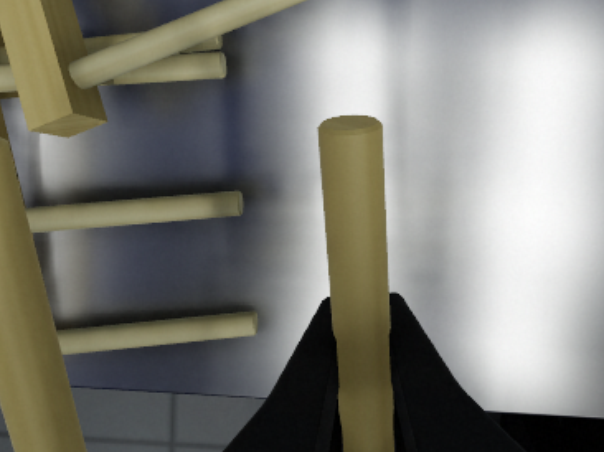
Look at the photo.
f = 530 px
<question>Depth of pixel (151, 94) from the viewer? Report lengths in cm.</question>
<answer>Along the camera's viewing axis, pixel (151, 94) is 21.4 centimetres out.</answer>
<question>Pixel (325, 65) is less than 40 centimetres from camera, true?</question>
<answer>yep</answer>
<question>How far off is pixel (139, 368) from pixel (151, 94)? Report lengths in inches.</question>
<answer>The distance from pixel (151, 94) to pixel (139, 368) is 4.6 inches.</answer>
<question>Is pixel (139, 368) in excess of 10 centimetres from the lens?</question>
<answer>yep</answer>
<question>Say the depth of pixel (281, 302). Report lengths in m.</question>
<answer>Pixel (281, 302) is at a depth of 0.233 metres.</answer>
